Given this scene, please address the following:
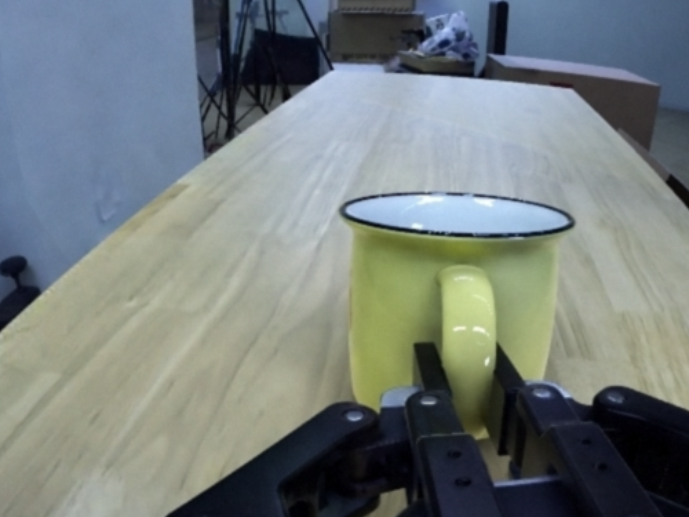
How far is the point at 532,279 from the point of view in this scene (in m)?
0.177

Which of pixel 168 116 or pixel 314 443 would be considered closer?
pixel 314 443

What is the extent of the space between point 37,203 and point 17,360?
1.070m

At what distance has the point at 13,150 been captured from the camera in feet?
3.429

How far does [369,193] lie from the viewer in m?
0.463

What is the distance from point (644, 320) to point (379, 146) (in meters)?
0.370

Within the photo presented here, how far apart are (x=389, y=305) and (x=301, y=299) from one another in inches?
5.47

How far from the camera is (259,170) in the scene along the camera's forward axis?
519 mm

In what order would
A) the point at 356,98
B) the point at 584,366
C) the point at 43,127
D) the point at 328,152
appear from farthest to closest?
the point at 43,127 → the point at 356,98 → the point at 328,152 → the point at 584,366

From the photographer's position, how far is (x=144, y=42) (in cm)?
150.8

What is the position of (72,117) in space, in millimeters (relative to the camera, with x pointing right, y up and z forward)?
(-723, 370, 1230)

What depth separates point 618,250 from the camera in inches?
14.63

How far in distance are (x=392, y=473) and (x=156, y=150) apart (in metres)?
1.766

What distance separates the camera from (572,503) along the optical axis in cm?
8.2

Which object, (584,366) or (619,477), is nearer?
(619,477)

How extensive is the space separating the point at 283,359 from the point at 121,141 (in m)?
1.439

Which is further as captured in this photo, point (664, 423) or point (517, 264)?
point (517, 264)

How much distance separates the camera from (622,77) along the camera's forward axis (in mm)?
1612

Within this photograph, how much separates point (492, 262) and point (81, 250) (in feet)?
4.644

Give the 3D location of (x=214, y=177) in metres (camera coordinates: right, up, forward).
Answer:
(-0.129, 0.080, 0.504)

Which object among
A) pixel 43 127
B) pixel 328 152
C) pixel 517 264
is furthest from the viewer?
pixel 43 127

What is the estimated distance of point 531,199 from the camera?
45.7cm

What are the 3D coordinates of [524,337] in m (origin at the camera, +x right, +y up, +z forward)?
(0.065, -0.029, 0.181)
